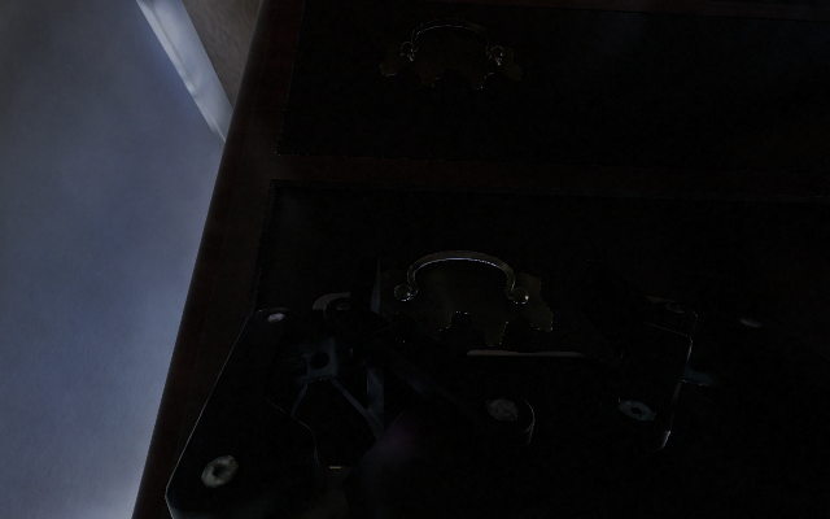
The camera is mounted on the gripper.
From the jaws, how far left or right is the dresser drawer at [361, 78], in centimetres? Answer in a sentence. I need to move sideways to line up with the dresser drawer at [361, 78], and the move is 6.2 cm left.
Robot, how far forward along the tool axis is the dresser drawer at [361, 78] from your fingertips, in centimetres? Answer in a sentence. The along-axis distance from the fingertips to the dresser drawer at [361, 78] works out to 13.2 cm.
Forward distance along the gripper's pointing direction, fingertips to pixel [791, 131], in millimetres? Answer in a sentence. The axial distance from the jaws to pixel [791, 131] is 110 mm.
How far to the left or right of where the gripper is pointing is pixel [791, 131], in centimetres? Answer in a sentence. The lateral shift required before the jaws line up with pixel [791, 131] is 23.0 cm right.
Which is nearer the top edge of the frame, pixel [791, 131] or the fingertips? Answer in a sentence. Pixel [791, 131] is closer to the top edge than the fingertips.
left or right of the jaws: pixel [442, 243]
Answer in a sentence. Pixel [442, 243] lies to the gripper's left.
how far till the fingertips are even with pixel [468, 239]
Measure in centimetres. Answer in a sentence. Depth-wise, along the approach, pixel [468, 239] lies in front of the fingers by 5.1 cm.
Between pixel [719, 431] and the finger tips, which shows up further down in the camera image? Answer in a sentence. In the camera image, pixel [719, 431] appears further down.
